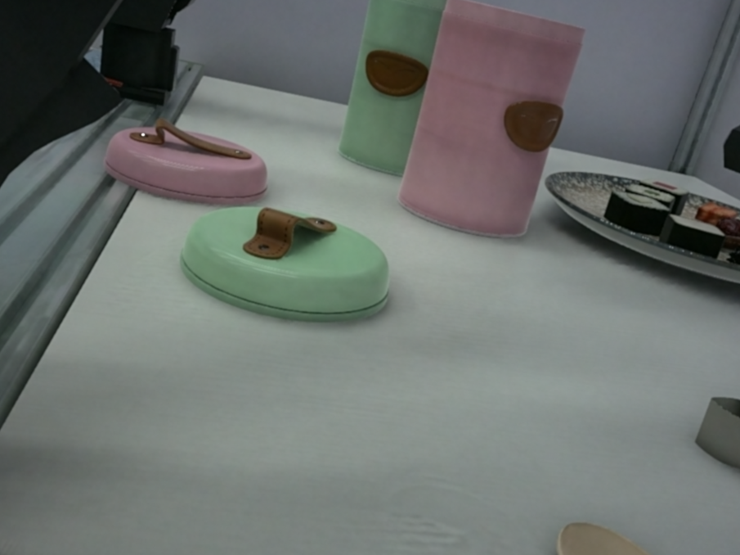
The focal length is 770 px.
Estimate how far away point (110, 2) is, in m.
0.178
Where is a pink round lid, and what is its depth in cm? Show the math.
Position in the image: (154, 151)
Edge pixels: (110, 140), (266, 193)
Apparent span = sqrt((266 - 110)^2 + (193 - 140)^2) = 165 px
Actual span: about 10.8 cm
Depth = focal length * actual span / apparent span = 770 * 10.8 / 165 = 50.4 cm
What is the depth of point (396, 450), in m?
0.282
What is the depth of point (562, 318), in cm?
44.8
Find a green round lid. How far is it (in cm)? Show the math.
Position in the image: (302, 283)
Edge pixels: (184, 244), (388, 285)
Apparent span = sqrt((388 - 184)^2 + (285 - 244)^2) = 208 px
Actual span: about 10.5 cm
Depth = focal length * actual span / apparent span = 770 * 10.5 / 208 = 38.9 cm
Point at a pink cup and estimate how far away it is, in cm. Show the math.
Position in the image: (513, 109)
Edge pixels: (462, 232), (517, 11)
Apparent span = sqrt((517 - 462)^2 + (232 - 11)^2) = 228 px
Actual span: about 15.6 cm
Depth = focal length * actual span / apparent span = 770 * 15.6 / 228 = 52.7 cm
